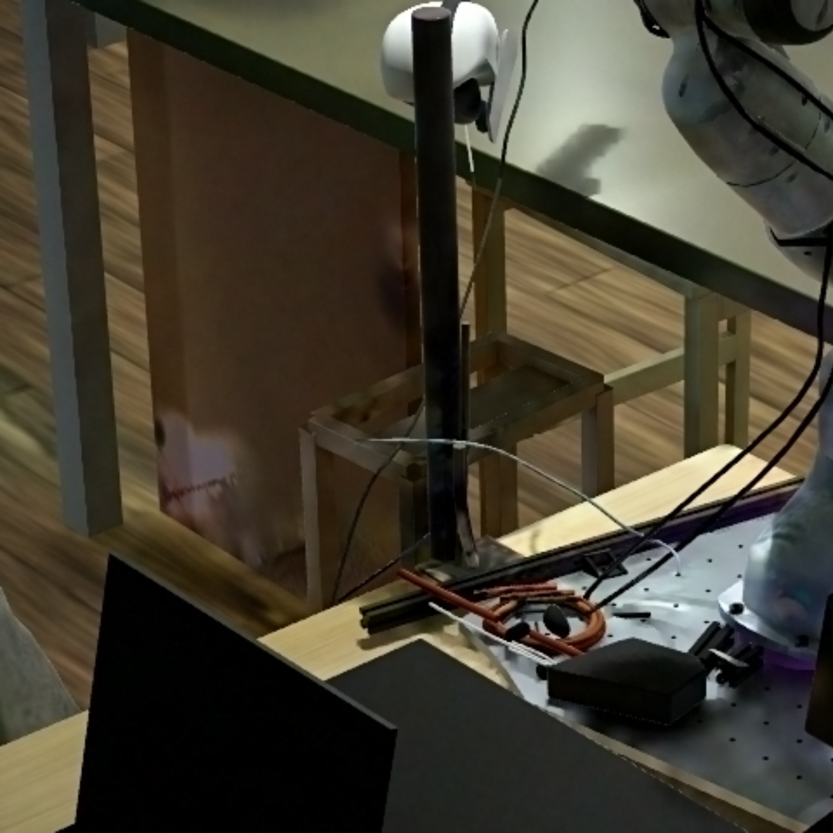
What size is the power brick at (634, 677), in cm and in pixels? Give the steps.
Real size ≈ 12.6 cm
Edges: (563, 661), (706, 694)
Size in pixels = √((706 − 563)² + (694 − 661)²) = 147 px
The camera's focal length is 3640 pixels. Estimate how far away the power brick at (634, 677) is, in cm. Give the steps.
Distance from the camera = focal length × real size ÷ size in pixels = 3640 × 12.6 ÷ 147 = 312.0 cm
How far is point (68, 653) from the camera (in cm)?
468.1
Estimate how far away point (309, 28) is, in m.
4.112
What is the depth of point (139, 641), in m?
2.885
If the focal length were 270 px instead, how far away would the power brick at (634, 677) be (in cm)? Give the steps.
Distance from the camera = focal length × real size ÷ size in pixels = 270 × 12.6 ÷ 147 = 23.1 cm
